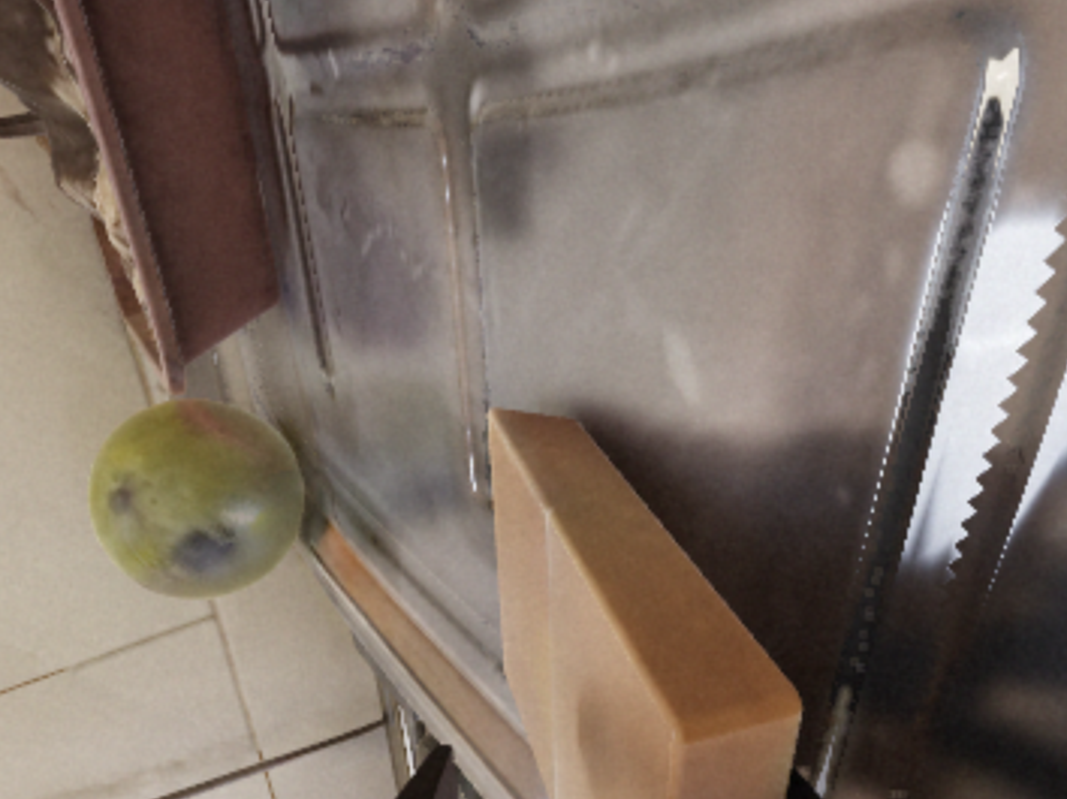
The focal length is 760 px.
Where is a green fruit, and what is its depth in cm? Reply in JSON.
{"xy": [191, 477], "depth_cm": 34.9}
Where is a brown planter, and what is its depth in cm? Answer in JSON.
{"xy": [137, 155], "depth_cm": 28.1}
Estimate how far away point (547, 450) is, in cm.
15.7
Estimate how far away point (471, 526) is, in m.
0.237
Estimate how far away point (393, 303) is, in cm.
23.4
